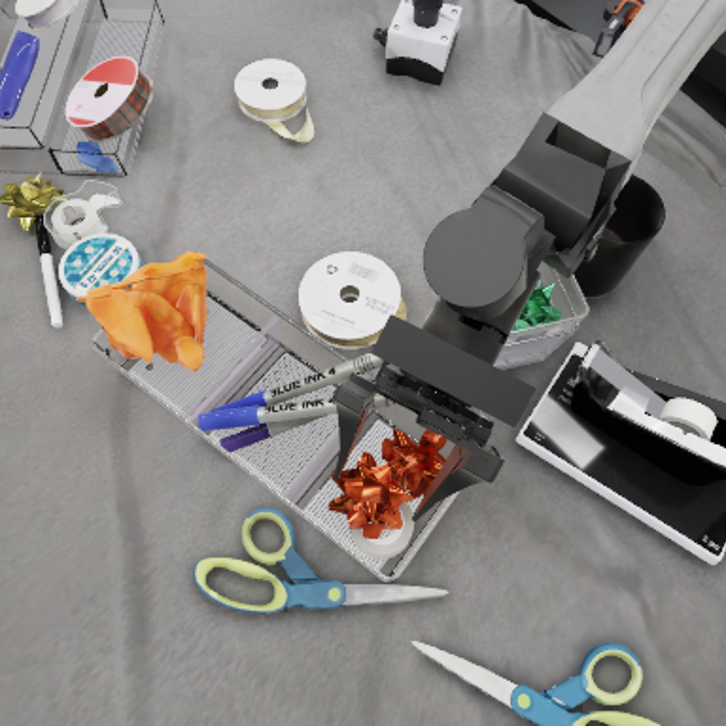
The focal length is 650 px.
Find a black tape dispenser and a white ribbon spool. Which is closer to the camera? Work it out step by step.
Black tape dispenser: at (604, 397), depth ≈ 54.9 cm
White ribbon spool: at (261, 99), depth ≈ 74.5 cm
Compare the depths: 54.9 < 74.5
Closer to the camera: black tape dispenser
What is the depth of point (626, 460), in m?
0.570
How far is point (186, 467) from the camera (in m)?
0.577
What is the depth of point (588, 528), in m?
0.560
